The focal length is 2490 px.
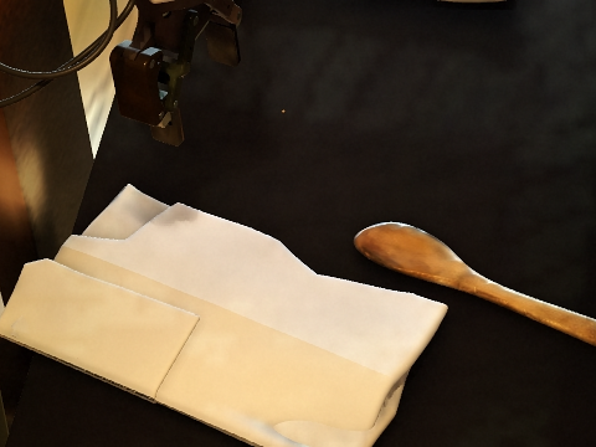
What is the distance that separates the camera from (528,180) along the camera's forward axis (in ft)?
6.118

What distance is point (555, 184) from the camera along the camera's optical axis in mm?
1862

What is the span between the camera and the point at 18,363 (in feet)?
8.489

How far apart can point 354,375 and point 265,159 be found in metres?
0.226

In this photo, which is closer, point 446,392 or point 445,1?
point 446,392

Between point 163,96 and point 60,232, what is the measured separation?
923mm

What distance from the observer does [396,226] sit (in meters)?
1.833

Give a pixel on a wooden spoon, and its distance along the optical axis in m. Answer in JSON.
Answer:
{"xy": [405, 253], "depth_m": 1.823}

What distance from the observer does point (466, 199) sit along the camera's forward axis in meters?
1.858

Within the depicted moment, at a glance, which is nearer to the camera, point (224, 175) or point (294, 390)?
point (294, 390)

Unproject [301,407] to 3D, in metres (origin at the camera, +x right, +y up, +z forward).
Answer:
(0.002, -0.129, 1.741)

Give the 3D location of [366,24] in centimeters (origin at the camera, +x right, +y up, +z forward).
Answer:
(5.4, 15.7, 196.1)

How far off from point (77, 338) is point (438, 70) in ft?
1.202

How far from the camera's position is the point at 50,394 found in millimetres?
1777

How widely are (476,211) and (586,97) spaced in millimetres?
137

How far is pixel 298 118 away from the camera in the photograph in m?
1.910

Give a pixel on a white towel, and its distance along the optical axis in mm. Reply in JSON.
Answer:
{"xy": [130, 297], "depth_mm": 1786}

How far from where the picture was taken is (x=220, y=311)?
1772 mm
